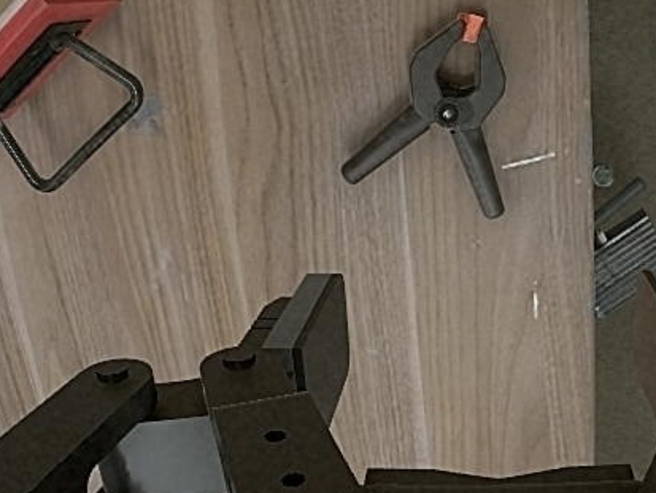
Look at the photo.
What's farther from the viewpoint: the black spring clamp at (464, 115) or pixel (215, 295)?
pixel (215, 295)

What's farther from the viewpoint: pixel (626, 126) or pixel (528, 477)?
pixel (626, 126)

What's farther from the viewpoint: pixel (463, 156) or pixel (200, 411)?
pixel (463, 156)

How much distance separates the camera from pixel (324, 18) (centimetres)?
43 cm

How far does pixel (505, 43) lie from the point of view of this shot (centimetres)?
41 cm

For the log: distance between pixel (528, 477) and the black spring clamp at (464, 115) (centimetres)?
34 cm

